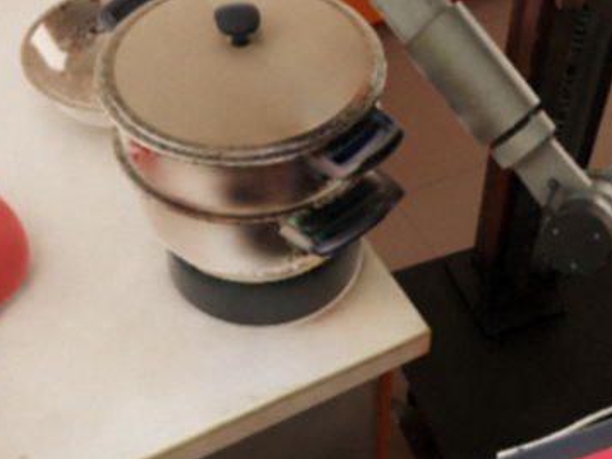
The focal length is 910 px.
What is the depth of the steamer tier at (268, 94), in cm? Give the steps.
True size ≈ 27.9 cm
Edge pixels: (98, 99), (380, 92)
Apparent size = √((380 − 98)² + (99 − 92)²) = 282 px
Depth = focal length × true size / apparent size = 910 × 27.9 / 282 = 90.0 cm
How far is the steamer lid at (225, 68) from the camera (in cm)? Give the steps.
True size ≈ 27.4 cm
Edge pixels: (105, 68), (376, 68)
Apparent size = 376 − 105 = 271 px
Depth = focal length × true size / apparent size = 910 × 27.4 / 271 = 92.0 cm
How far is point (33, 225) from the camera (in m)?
1.19
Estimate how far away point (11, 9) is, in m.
1.46
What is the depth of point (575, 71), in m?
1.25
